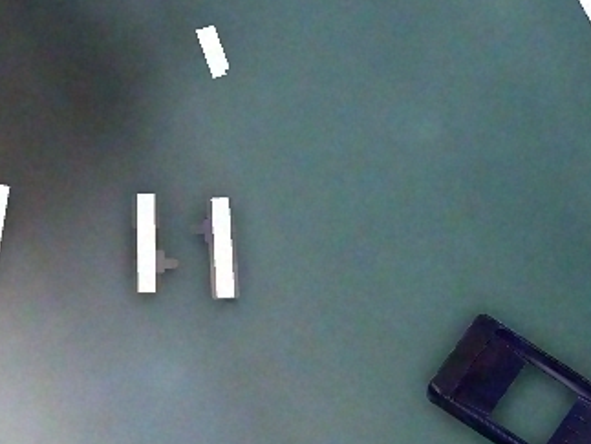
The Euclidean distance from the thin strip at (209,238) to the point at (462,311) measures 0.11 m.
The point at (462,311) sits 1.96 m from the camera.
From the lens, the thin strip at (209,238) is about 1.96 m away.
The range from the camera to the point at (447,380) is 1.93 m.
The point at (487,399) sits 1.94 m from the camera.
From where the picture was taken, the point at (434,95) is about 1.99 m away.
